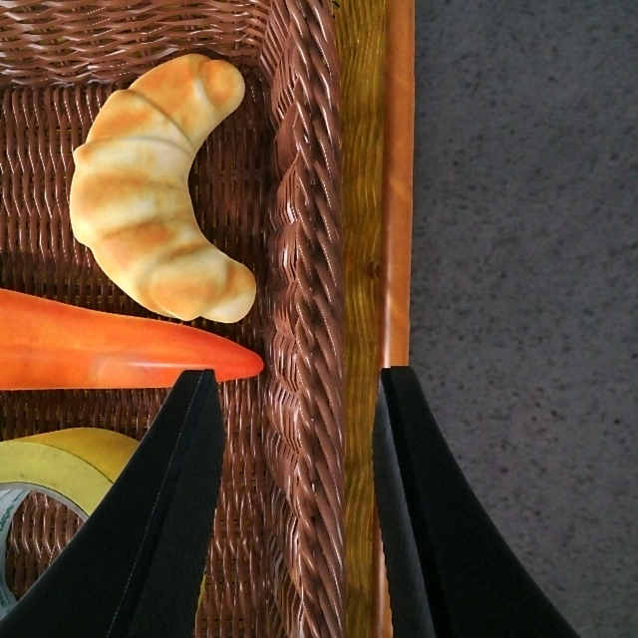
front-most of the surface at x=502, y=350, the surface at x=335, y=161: The surface at x=335, y=161
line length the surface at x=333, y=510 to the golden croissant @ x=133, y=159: 148 millimetres
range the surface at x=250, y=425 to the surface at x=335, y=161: 118 millimetres
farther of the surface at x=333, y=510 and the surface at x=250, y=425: The surface at x=250, y=425
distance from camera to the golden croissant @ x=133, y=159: 240 millimetres
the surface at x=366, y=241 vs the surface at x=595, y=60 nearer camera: The surface at x=366, y=241
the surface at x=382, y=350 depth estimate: 211 millimetres
